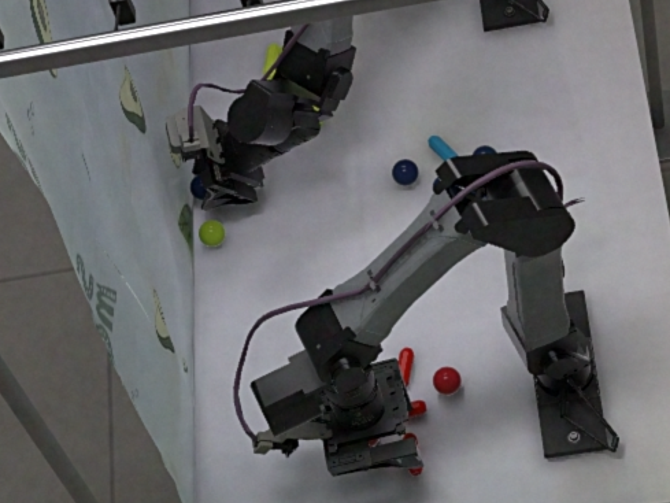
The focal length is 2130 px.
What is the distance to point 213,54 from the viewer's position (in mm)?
2843

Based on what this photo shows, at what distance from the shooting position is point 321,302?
86.63 inches

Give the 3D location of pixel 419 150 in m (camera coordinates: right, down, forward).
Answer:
(0.107, -0.128, 2.700)

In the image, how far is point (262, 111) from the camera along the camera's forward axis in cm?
249.2

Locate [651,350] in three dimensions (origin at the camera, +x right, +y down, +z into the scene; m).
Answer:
(0.370, 0.115, 2.492)

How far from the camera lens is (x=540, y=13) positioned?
277.7 centimetres

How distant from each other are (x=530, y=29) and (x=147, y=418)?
2.566ft

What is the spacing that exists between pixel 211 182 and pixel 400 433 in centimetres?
42.9

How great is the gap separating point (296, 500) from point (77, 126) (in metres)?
0.54

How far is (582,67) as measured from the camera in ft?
8.92

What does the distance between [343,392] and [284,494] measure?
0.29 meters

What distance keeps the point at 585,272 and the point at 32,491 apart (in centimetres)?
120.3

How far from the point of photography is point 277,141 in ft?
8.33

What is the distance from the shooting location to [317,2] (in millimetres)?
1527

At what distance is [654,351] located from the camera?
8.172 ft

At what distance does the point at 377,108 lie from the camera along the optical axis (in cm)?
274.6

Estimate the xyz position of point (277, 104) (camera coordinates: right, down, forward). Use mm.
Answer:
(-68, -172, 2508)
